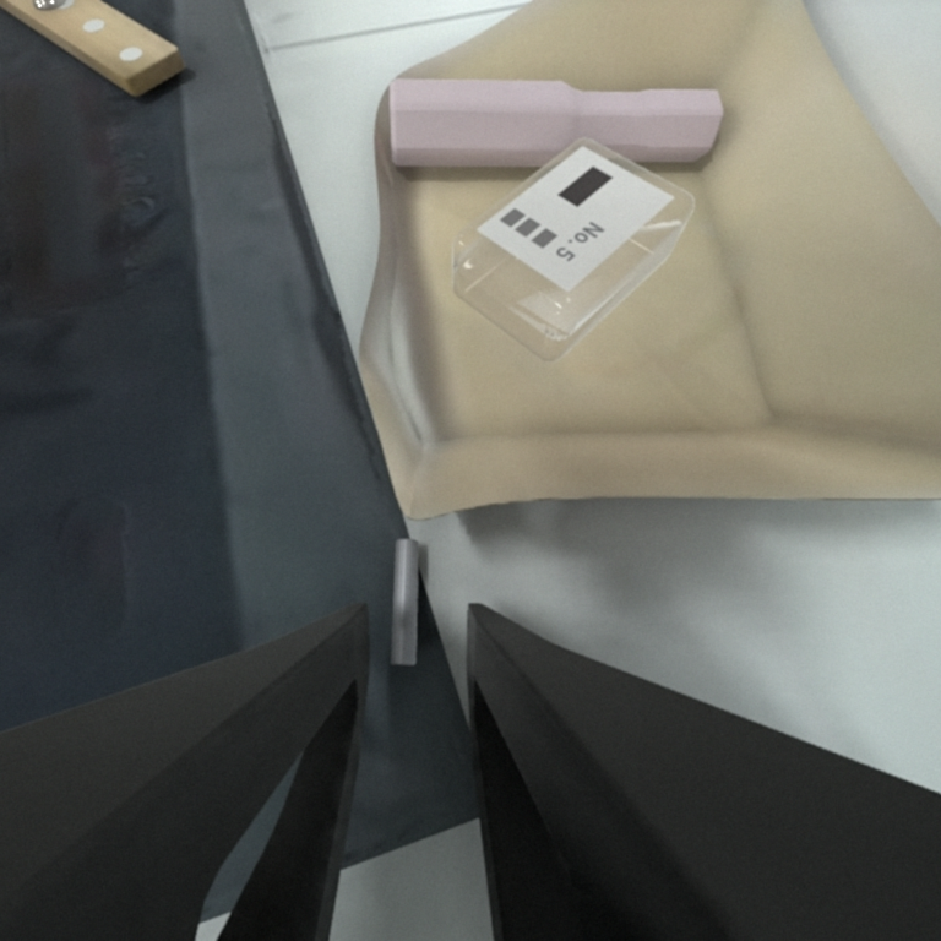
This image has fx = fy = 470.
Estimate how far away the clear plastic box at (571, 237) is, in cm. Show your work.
Physical span ≈ 5.7 cm
Edges: (486, 317), (645, 169)
Span in the image = √((645 − 486)² + (317 − 169)²) = 217 px
Distance = focal length × physical span ÷ span in the image = 470 × 5.7 ÷ 217 = 12.3 cm
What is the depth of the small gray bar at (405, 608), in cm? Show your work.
Physical span ≈ 2.6 cm
Edges: (403, 663), (408, 539)
Span in the image = √((408 − 403)² + (663 − 539)²) = 124 px
Distance = focal length × physical span ÷ span in the image = 470 × 2.6 ÷ 124 = 9.9 cm
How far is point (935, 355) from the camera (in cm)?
9.7
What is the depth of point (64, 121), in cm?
17.1
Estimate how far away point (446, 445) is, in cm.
11.8
